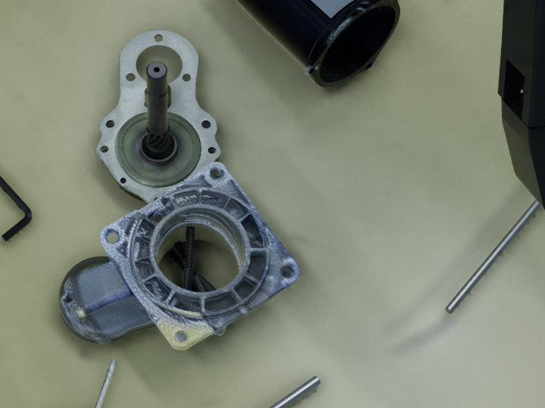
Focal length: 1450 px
Give the true size of the grey cast housing near (115, 295) along its longest axis. In cm, please. Round it.

13cm

Could you tell me the width of the grey cast housing near (115, 295)? In cm, please. Round it.

9cm

